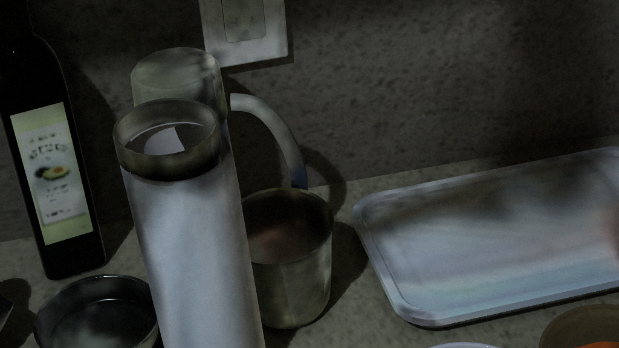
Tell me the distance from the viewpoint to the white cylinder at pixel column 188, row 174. 676 millimetres.
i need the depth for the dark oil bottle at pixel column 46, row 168 845 millimetres.
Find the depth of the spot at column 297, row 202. 866 millimetres.
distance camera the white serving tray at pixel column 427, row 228 902 millimetres.
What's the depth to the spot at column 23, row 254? 944 millimetres.
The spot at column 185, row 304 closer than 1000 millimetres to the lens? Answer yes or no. Yes.
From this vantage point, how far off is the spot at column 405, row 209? 929 millimetres.
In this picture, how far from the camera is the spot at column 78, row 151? 851 millimetres.
